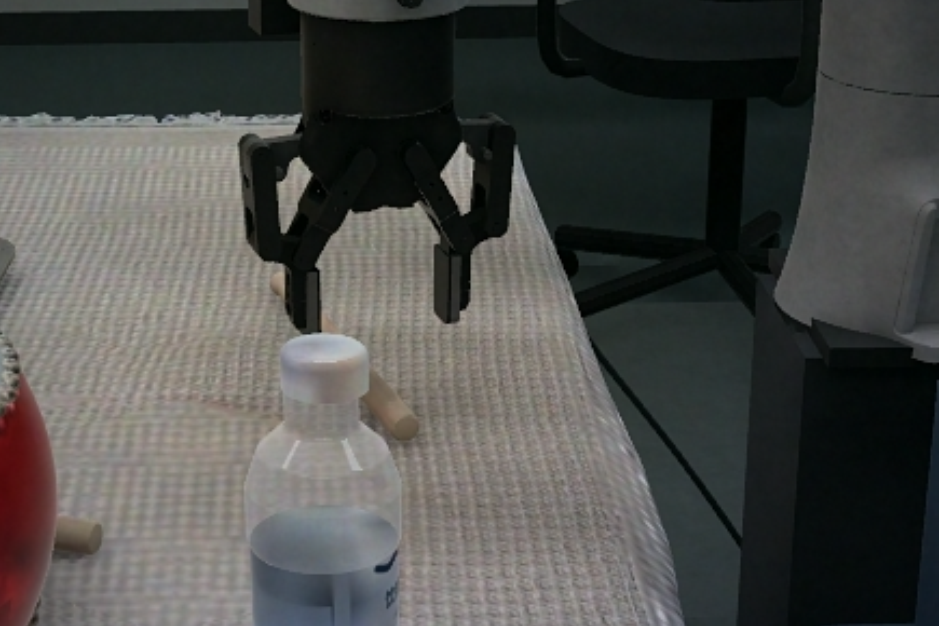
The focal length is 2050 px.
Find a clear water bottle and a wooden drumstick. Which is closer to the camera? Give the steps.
Clear water bottle: at (339, 570), depth ≈ 70.6 cm
Wooden drumstick: at (398, 415), depth ≈ 103.0 cm
Comparison: 70.6 < 103.0
Answer: clear water bottle
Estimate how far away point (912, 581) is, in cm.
119.5
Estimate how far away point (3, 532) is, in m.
0.776
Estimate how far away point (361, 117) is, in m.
0.997
